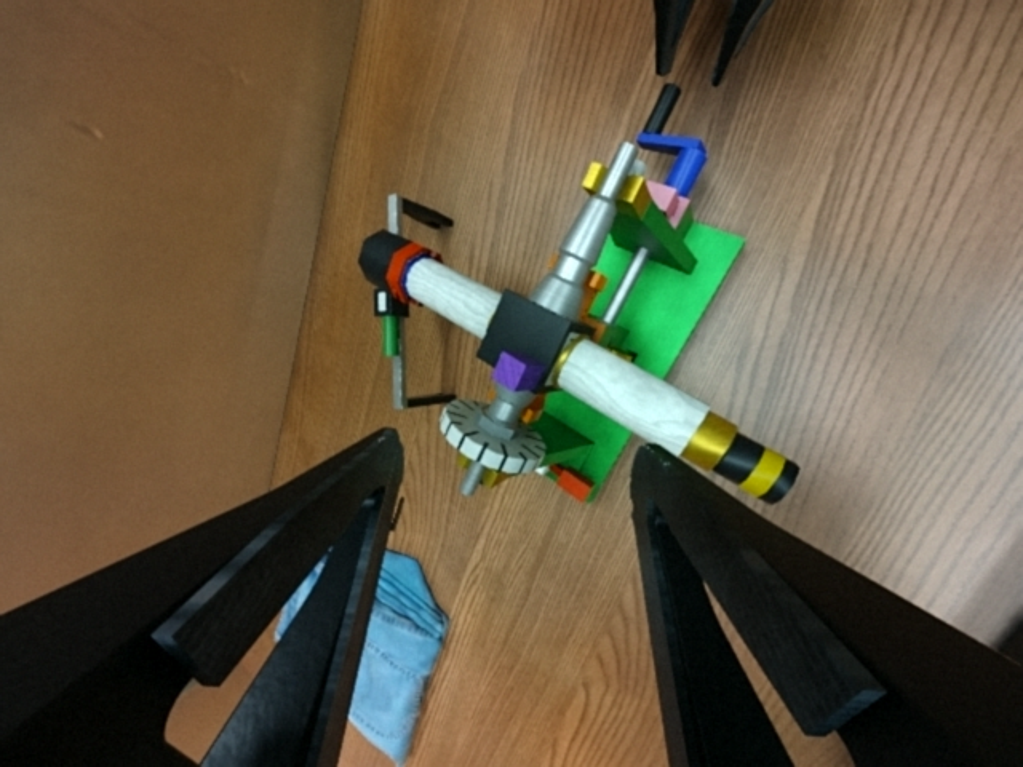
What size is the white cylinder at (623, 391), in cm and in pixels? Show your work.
True size ≈ 8.3 cm
Edges: (561, 356), (727, 450)
Size in pixels = √((727 - 561)² + (450 - 356)²) = 191 px
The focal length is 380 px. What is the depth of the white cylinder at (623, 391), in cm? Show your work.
Depth = focal length · true size / size in pixels = 380 · 8.3 / 191 = 16.5 cm
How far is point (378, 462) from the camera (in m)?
0.080
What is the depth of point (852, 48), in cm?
26.7
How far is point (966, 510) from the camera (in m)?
0.254
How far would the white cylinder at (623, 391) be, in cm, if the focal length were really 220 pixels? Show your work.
Depth = focal length · true size / size in pixels = 220 · 8.3 / 191 = 9.6 cm
